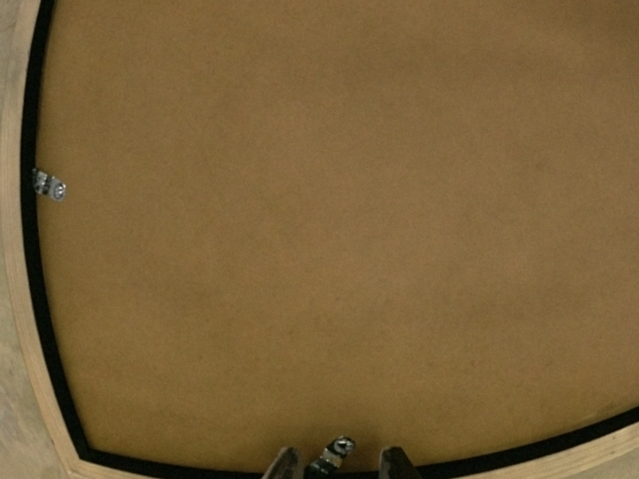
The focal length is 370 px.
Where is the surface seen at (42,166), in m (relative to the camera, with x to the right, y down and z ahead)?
(-0.107, -0.026, 0.112)

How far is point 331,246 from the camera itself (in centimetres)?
10.4

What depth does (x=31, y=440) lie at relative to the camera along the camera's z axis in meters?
0.140

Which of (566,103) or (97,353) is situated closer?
(566,103)

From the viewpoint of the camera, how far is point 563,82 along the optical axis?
0.093 meters

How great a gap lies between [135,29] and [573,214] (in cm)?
16.1

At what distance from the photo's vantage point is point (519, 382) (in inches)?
4.00

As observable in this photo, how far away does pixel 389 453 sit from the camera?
9.0 centimetres

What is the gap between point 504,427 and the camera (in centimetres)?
10.3

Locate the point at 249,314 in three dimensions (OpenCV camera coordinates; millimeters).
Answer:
(-21, 22, 107)

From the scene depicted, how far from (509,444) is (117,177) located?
0.162m

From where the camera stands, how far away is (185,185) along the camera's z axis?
0.349ft

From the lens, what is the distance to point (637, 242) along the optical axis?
94 mm

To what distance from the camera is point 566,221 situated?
3.80 inches

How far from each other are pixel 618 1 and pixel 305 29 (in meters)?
0.123

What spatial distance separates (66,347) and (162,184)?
0.256ft

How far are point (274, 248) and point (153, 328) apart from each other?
50mm

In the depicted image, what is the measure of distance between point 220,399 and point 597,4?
0.196m

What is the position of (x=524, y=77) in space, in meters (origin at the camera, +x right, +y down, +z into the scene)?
(0.063, -0.050, 0.094)
